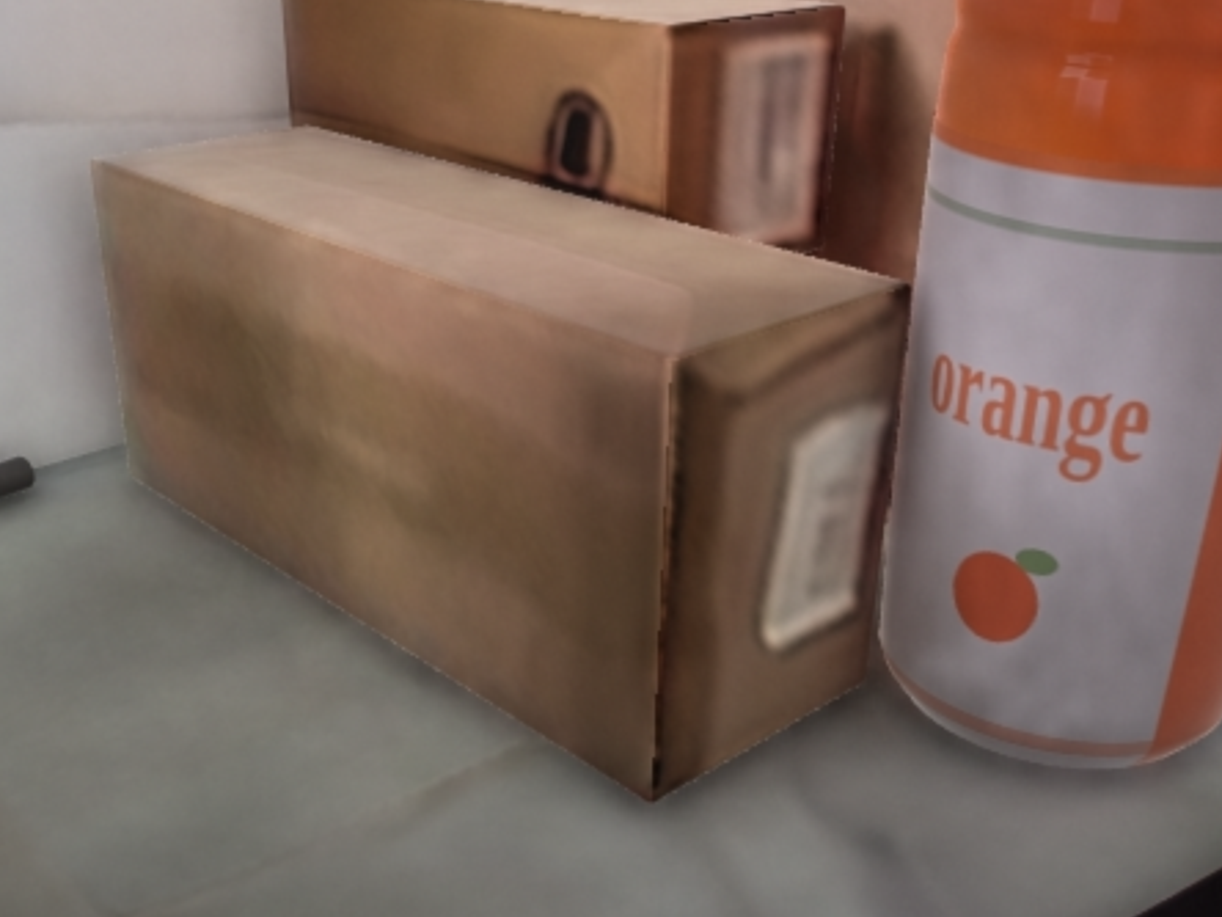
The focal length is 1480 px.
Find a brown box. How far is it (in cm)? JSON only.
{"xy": [546, 362], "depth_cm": 32.9}
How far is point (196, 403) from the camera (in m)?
0.462
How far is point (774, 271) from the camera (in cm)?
35.8
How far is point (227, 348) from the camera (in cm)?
43.7
